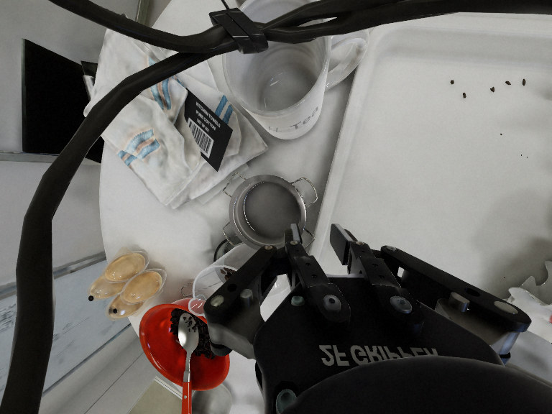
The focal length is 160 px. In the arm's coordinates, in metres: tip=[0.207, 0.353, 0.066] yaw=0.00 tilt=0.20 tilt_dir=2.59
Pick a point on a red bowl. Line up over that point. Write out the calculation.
Red bowl: pixel (162, 347)
Spot straight below the gripper: (312, 215)
Gap right in the image ~ -0.257 m
Gap up in the image ~ -0.247 m
Image right, in the arm's axes = (cos(yaw), sin(yaw)) = (cos(0.00), sin(0.00)) = (1.000, 0.000)
Image up, in the arm's axes = (-sin(yaw), cos(yaw)) = (0.000, 1.000)
Move = gap right * image right + gap up * image up = -0.257 * (1.000, 0.000) + (-0.247) * (0.000, 1.000) = (-0.257, -0.247) m
Target = tip + move = (0.207, 0.353) + (-0.257, -0.247) = (-0.050, 0.106) m
Distance to move = sqrt((-0.257)**2 + (-0.247)**2) = 0.356 m
Lined up already (within 0.02 m)? 0.356 >= 0.02, so no
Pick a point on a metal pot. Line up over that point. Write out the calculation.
Metal pot: pixel (264, 208)
Spot straight below the gripper: (312, 215)
Gap right in the image ~ -0.067 m
Gap up in the image ~ 0.011 m
Image right, in the arm's axes = (cos(yaw), sin(yaw)) = (cos(0.00), sin(0.00)) = (1.000, 0.000)
Image up, in the arm's axes = (-sin(yaw), cos(yaw)) = (0.000, 1.000)
Move = gap right * image right + gap up * image up = -0.067 * (1.000, 0.000) + 0.011 * (0.000, 1.000) = (-0.067, 0.011) m
Target = tip + move = (0.207, 0.353) + (-0.067, 0.011) = (0.140, 0.364) m
Distance to move = sqrt((-0.067)**2 + 0.011**2) = 0.068 m
Lined up already (within 0.02 m)? 0.068 >= 0.02, so no
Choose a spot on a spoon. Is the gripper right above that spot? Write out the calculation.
Spoon: pixel (192, 343)
Spot straight below the gripper: (312, 215)
Gap right in the image ~ -0.201 m
Gap up in the image ~ -0.237 m
Image right, in the arm's axes = (cos(yaw), sin(yaw)) = (cos(0.00), sin(0.00)) = (1.000, 0.000)
Image up, in the arm's axes = (-sin(yaw), cos(yaw)) = (0.000, 1.000)
Move = gap right * image right + gap up * image up = -0.201 * (1.000, 0.000) + (-0.237) * (0.000, 1.000) = (-0.201, -0.237) m
Target = tip + move = (0.207, 0.353) + (-0.201, -0.237) = (0.006, 0.116) m
Distance to move = sqrt((-0.201)**2 + (-0.237)**2) = 0.311 m
Lined up (within 0.02 m)? 0.311 >= 0.02, so no
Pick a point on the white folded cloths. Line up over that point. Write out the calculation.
White folded cloths: pixel (134, 134)
Spot straight below the gripper: (312, 215)
Gap right in the image ~ -0.212 m
Gap up in the image ~ 0.106 m
Image right, in the arm's axes = (cos(yaw), sin(yaw)) = (cos(0.00), sin(0.00)) = (1.000, 0.000)
Image up, in the arm's axes = (-sin(yaw), cos(yaw)) = (0.000, 1.000)
Move = gap right * image right + gap up * image up = -0.212 * (1.000, 0.000) + 0.106 * (0.000, 1.000) = (-0.212, 0.106) m
Target = tip + move = (0.207, 0.353) + (-0.212, 0.106) = (-0.005, 0.459) m
Distance to move = sqrt((-0.212)**2 + 0.106**2) = 0.237 m
Lined up already (within 0.02 m)? 0.237 >= 0.02, so no
